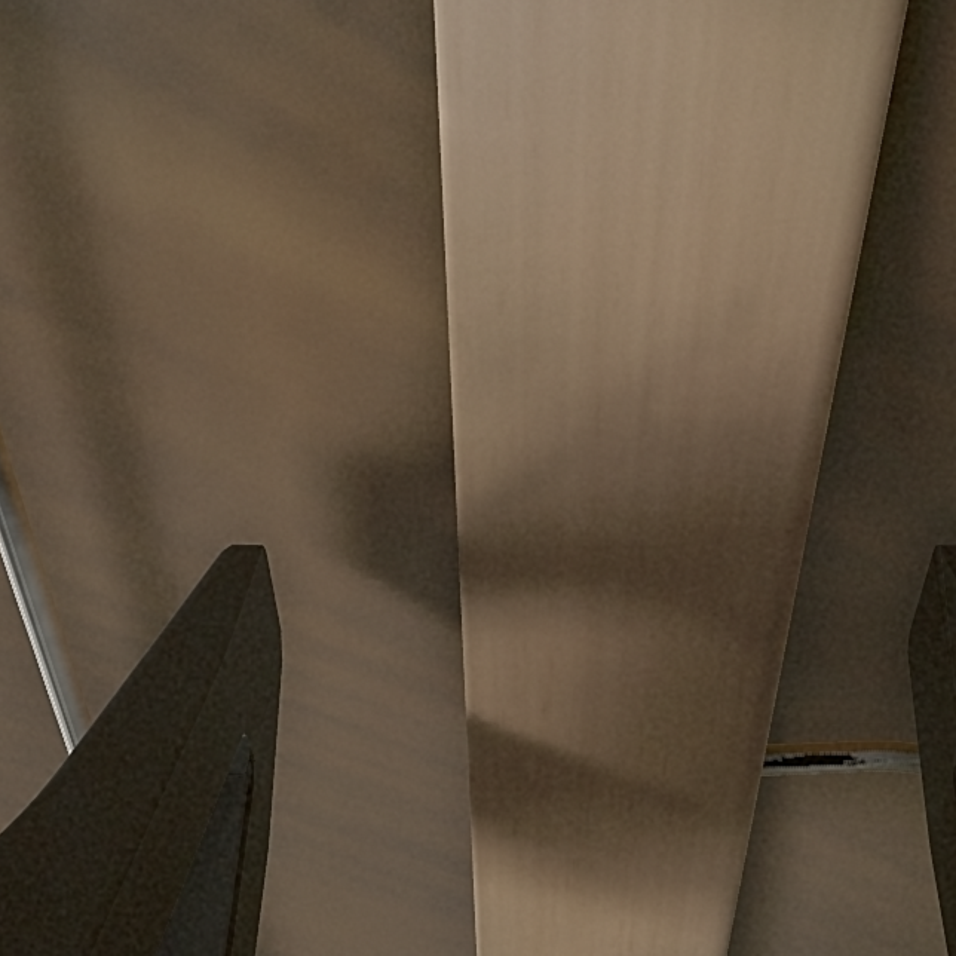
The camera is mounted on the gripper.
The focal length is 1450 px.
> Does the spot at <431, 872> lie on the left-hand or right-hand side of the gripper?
Left.
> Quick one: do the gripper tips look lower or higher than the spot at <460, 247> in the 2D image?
Lower.
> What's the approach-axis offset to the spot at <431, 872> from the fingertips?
0.9 cm.
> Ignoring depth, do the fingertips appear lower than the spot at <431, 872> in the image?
No.
